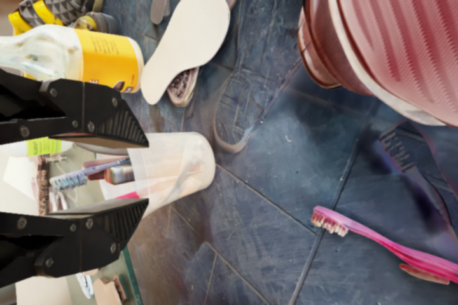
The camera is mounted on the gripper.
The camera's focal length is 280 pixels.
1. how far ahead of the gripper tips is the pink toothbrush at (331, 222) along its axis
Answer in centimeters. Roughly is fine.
Approximately 6 cm.
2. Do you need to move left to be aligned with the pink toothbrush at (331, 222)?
no
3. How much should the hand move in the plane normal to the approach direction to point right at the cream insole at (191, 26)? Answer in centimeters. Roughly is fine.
It's 1 cm right and 18 cm up in the gripper's frame.
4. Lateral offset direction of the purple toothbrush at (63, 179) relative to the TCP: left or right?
From what I can see, left.
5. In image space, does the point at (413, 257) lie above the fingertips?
No.
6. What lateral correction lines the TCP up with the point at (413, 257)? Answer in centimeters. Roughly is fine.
Estimate: 21 cm right.
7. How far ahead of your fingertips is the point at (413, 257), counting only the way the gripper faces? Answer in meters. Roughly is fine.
Still 0.02 m.
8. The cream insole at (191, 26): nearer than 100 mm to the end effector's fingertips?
no
